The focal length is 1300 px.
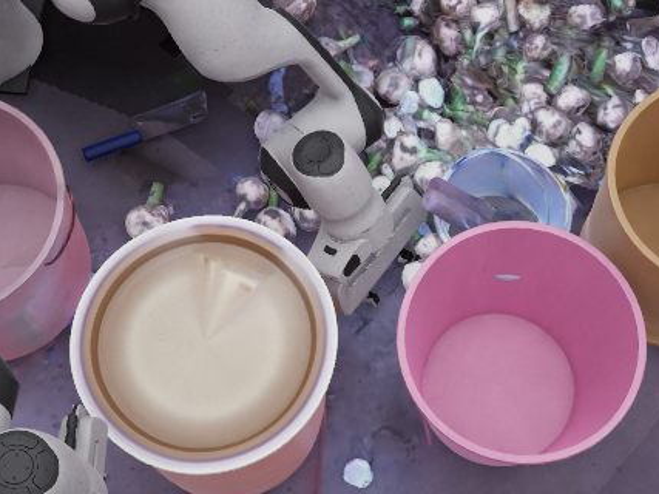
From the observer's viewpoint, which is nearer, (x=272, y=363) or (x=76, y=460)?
(x=76, y=460)

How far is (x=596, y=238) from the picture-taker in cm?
171.8

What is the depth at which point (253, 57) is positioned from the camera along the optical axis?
5.149ft

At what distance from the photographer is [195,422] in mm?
1485

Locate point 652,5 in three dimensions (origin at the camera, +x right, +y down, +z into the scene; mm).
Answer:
(473, -355, 1916)

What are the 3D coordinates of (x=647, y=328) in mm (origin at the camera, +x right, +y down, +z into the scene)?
(432, 110, 1775)

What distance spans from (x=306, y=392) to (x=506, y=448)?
428 mm

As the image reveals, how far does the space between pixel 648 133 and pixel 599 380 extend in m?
0.333

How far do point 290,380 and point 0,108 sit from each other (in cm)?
52.7

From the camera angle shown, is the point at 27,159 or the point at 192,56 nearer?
the point at 192,56

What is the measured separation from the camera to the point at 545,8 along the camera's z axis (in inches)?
72.65

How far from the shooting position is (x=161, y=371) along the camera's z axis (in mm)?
1506

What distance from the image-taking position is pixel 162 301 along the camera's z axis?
5.031 ft

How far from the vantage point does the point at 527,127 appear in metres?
1.907

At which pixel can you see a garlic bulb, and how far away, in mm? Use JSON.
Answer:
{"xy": [533, 98], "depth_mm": 1913}

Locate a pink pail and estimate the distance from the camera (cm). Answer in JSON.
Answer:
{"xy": [556, 368], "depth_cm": 182.9}

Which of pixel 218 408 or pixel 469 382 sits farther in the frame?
pixel 469 382

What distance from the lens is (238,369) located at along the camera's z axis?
59.23 inches

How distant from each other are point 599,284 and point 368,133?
1.192 feet
